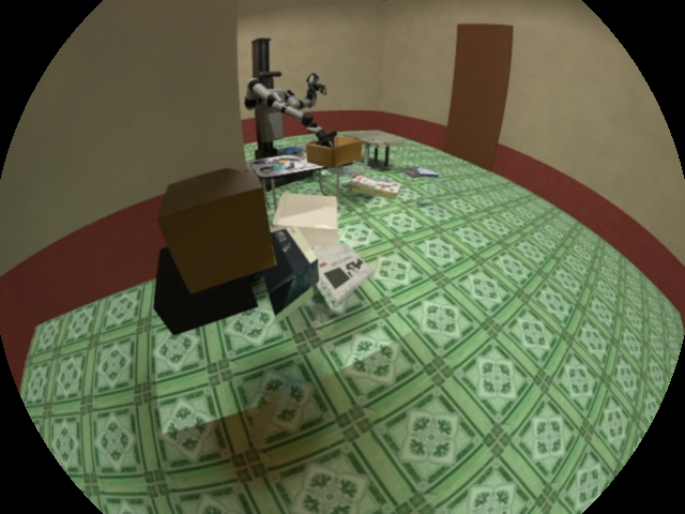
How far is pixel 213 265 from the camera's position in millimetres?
709

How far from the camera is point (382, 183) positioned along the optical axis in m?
1.762

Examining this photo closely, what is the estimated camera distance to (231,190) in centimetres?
65.3

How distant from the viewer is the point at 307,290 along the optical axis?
922mm

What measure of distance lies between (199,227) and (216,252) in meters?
0.104

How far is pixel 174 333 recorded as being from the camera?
75.1 cm

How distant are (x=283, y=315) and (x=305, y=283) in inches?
5.78

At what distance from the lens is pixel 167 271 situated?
0.796 meters

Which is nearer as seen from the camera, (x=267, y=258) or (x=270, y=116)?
(x=267, y=258)

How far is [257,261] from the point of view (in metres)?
0.796

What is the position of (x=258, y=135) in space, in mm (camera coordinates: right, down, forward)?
(-684, -989, 1719)

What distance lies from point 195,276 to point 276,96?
1170 millimetres

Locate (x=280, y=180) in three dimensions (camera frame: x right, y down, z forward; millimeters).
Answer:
(-460, -572, 1708)

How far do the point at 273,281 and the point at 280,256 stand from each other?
132 mm

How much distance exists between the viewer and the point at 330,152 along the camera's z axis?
122.5cm

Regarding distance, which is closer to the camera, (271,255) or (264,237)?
(264,237)

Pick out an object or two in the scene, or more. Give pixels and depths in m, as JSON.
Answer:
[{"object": "light grey box", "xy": [343, 276], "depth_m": 1.021}, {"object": "printed board game box", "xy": [373, 183], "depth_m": 1.755}, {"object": "black box", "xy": [239, 298], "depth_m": 0.832}, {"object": "carton", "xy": [219, 209], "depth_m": 0.625}, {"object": "model kit box", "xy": [284, 283], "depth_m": 0.788}, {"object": "open brown cardboard box", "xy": [331, 159], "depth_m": 1.244}]

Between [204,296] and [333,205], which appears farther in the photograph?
[333,205]
